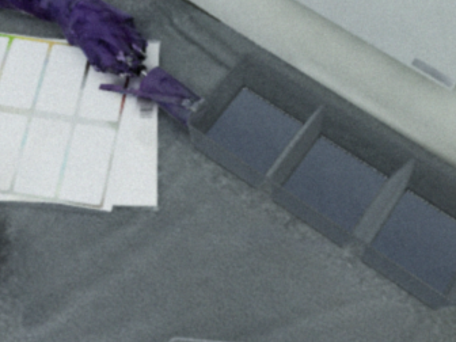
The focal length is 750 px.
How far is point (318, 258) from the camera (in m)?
0.797
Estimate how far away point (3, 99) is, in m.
0.886
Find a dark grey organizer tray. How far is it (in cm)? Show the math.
Position in the image: (394, 186)
Edge pixels: (315, 229), (376, 130)
Apparent span = sqrt((376 - 315)^2 + (229 - 130)^2) = 116 px
True span ≈ 12.8 cm
Depth = focal length * true span / apparent span = 750 * 12.8 / 116 = 82.8 cm
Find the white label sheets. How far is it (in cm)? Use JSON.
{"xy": [14, 95], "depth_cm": 89.0}
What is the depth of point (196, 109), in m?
0.838
